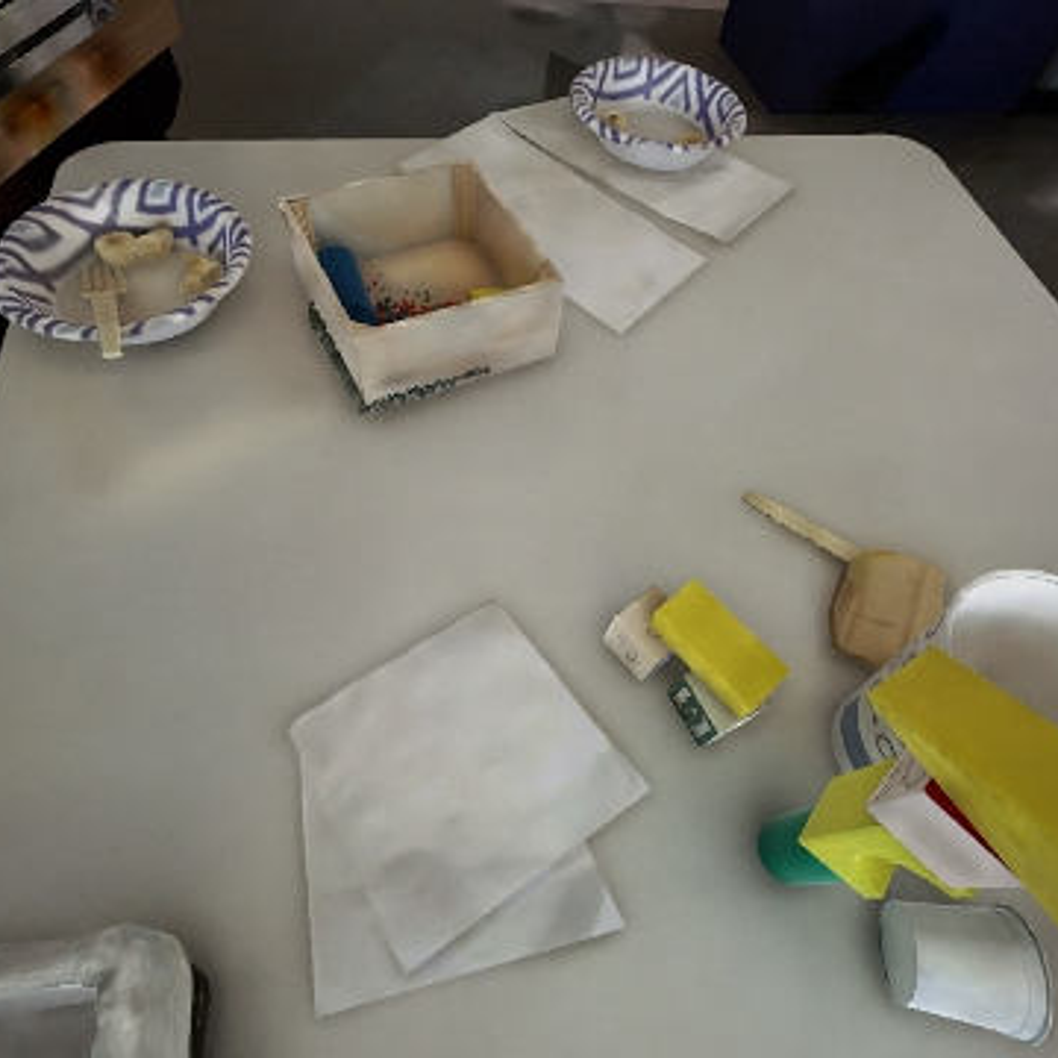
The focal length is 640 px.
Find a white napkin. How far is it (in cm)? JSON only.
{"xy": [442, 883], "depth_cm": 27.3}
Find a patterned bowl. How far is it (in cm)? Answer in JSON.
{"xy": [680, 92], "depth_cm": 59.2}
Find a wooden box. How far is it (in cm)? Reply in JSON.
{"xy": [415, 218], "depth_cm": 45.0}
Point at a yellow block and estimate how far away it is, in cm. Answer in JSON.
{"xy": [1038, 786], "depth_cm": 15.1}
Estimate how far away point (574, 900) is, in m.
0.274
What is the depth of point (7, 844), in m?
0.268
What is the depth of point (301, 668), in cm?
31.6
